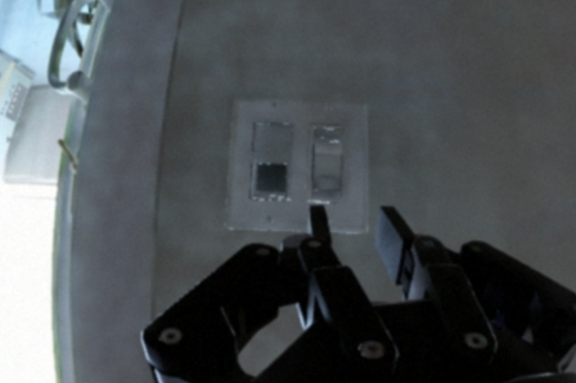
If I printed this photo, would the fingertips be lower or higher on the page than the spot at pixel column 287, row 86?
lower
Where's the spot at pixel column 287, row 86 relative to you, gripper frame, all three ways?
left: 3.0 centimeters / up: 5.7 centimeters / forward: 16.2 centimeters
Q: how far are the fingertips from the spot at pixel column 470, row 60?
26.0 centimeters
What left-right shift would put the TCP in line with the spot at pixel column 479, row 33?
right: 18.0 centimeters
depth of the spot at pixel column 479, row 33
31.5 centimeters
